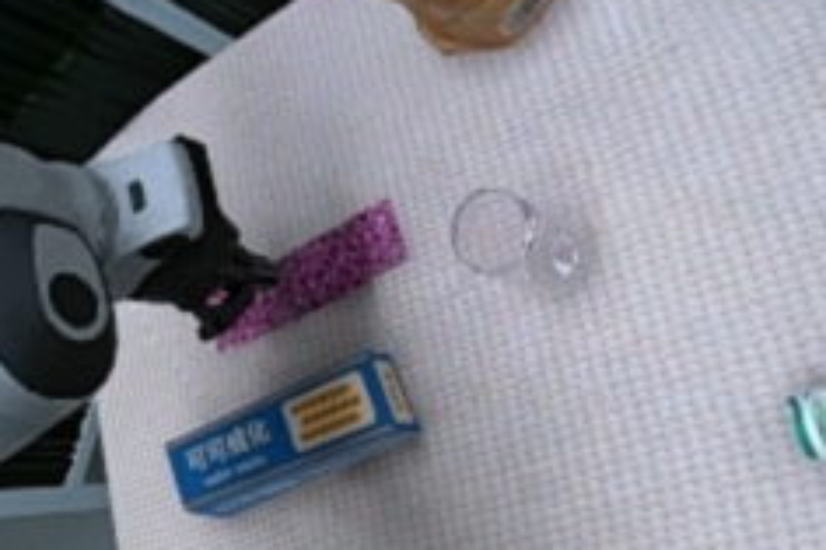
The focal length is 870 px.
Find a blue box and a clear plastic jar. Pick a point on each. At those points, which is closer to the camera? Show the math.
Blue box: pixel (281, 443), depth ~ 67.3 cm
Clear plastic jar: pixel (491, 232), depth ~ 59.6 cm
Depths: 59.6 < 67.3
Closer: clear plastic jar
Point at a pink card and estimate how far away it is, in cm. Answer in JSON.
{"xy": [320, 271], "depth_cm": 72.4}
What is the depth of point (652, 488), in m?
0.551
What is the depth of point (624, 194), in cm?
59.5
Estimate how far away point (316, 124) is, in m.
0.763
